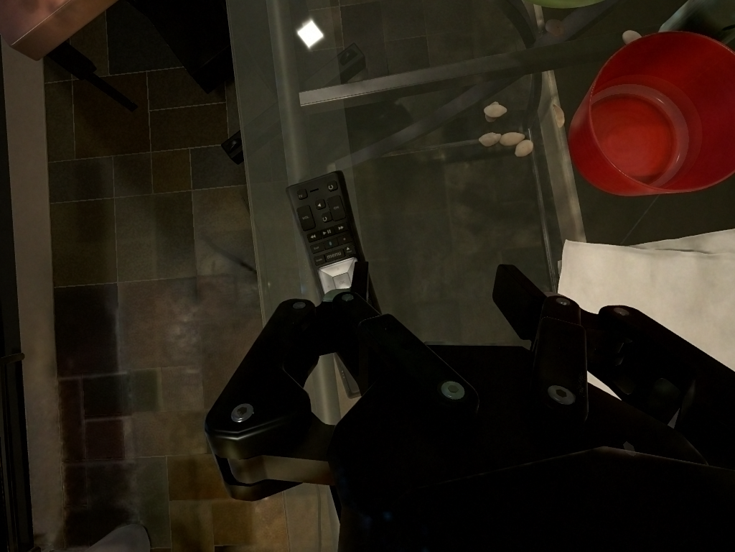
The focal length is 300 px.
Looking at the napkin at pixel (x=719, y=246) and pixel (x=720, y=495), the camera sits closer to pixel (x=720, y=495).
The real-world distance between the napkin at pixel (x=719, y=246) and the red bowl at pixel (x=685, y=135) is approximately 3.9 in.
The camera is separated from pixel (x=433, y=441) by 2.6 in.
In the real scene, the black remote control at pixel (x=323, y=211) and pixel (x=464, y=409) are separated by 8.2 in, point to point.
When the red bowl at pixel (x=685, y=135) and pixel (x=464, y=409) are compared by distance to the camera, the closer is pixel (x=464, y=409).
